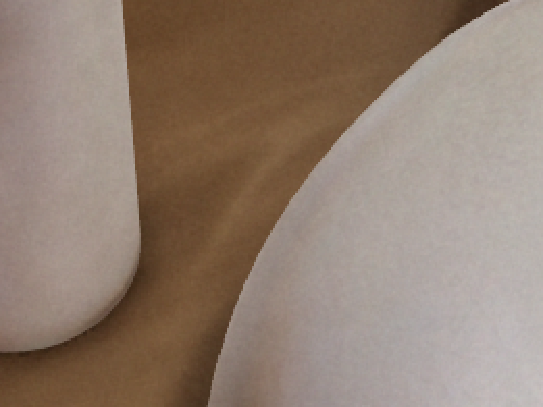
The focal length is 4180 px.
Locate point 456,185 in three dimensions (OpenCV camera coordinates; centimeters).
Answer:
(3.6, -0.3, 80.4)

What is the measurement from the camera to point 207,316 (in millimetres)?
896

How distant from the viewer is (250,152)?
3.023 feet

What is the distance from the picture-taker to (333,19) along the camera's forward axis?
94.2 centimetres

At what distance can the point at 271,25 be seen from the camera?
94.2 centimetres

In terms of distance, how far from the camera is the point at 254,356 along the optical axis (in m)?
0.825

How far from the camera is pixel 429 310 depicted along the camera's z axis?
2.596ft

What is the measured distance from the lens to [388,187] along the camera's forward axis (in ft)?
2.676

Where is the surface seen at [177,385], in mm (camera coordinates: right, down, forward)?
(-20, 39, 886)

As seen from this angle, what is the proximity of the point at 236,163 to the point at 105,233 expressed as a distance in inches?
2.22

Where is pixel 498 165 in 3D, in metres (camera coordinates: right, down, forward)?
(0.043, -0.007, 0.803)

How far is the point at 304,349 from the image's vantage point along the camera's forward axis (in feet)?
2.654

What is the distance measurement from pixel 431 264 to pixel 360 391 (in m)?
0.028

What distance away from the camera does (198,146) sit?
3.027 feet
